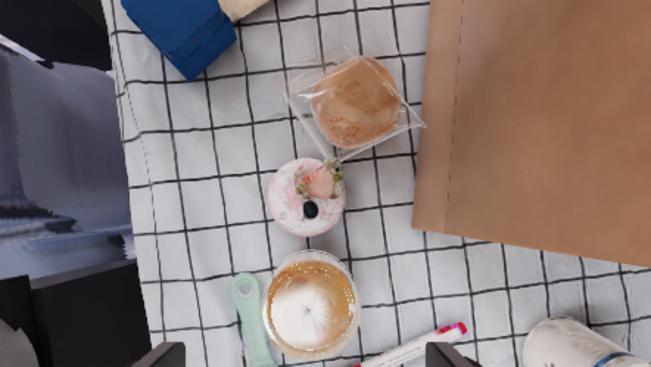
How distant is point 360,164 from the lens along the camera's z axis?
1.143ft

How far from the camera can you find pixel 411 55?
36.2 centimetres

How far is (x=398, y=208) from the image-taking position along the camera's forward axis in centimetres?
34.6

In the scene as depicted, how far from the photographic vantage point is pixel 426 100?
34.6 cm

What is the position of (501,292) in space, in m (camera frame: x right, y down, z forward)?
(0.174, 0.111, 0.343)

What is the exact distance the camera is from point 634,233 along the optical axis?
0.455 ft

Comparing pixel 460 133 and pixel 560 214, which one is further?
pixel 460 133

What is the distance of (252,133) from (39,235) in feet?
1.220

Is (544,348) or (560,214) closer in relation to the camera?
(560,214)

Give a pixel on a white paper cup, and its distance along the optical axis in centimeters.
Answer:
(563,351), 29.8 centimeters

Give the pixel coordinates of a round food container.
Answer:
[318,288]

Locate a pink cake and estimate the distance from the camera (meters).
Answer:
(298,208), 0.302 meters

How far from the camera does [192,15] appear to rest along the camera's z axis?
0.299 meters

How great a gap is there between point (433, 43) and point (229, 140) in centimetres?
21.3

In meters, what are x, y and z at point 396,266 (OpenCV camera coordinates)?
(0.070, 0.084, 0.341)

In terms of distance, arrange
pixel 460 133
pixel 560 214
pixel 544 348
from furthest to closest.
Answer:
pixel 544 348
pixel 460 133
pixel 560 214

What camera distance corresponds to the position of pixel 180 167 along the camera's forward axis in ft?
1.099

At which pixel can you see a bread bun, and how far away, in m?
(355, 93), 0.305 m

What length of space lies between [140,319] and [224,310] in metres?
0.253

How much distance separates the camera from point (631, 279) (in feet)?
1.140

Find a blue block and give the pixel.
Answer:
(177, 24)

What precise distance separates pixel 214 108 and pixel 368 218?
185 mm
